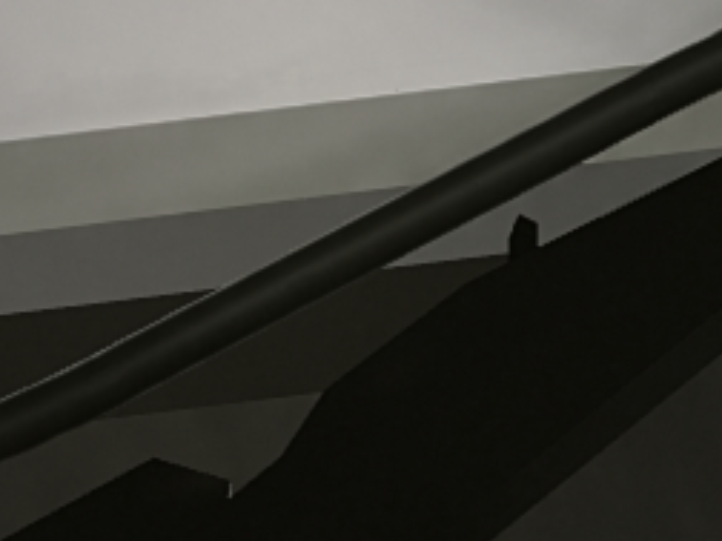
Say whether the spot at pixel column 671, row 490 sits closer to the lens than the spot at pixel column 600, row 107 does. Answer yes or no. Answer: no
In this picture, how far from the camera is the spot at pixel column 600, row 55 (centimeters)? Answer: approx. 103.0 cm
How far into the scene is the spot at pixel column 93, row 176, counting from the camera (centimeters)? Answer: approx. 102.9 cm
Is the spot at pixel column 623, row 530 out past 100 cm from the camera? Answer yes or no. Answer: yes
